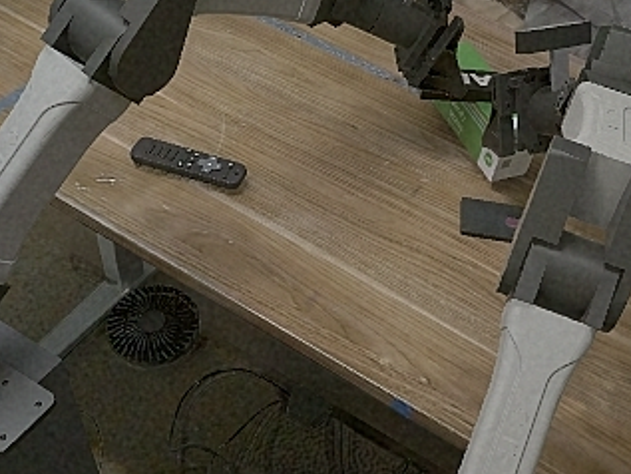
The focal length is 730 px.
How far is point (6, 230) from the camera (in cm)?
60.9
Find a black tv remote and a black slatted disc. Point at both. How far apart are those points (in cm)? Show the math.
Black tv remote: pixel (148, 148), depth: about 89.9 cm
Black slatted disc: pixel (156, 327), depth: about 166.1 cm
Difference in the image plane: about 39.0 cm
Depth difference = 166.1 - 89.9 = 76.2 cm
Distance = sqrt(difference in the image plane^2 + depth difference^2) = sqrt(39.0^2 + 76.2^2) = 85.6 cm
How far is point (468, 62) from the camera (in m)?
1.016
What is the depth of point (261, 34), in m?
1.130
